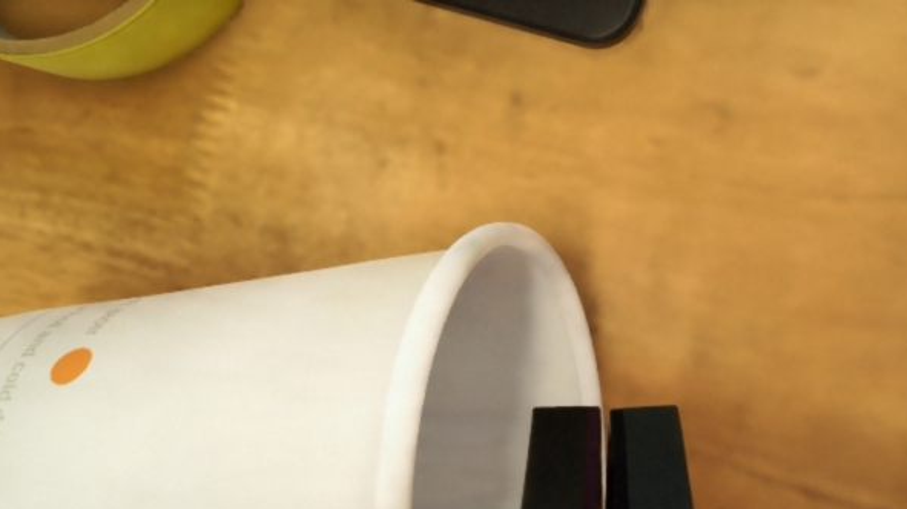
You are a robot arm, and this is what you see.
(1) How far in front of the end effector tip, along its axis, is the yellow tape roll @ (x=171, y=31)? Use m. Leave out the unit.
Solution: 0.14
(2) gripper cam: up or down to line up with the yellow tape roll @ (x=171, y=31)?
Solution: up
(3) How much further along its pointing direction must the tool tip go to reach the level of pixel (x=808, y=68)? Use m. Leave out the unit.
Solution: 0.12
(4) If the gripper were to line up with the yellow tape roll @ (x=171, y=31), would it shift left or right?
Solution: left
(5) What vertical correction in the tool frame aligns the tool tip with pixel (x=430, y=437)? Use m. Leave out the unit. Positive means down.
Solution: +0.06
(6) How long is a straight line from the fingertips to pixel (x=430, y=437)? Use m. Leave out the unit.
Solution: 0.12
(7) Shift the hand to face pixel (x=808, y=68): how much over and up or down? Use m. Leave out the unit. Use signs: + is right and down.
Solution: (+0.04, -0.01)
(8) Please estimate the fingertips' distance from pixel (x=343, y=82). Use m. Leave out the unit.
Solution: 0.15
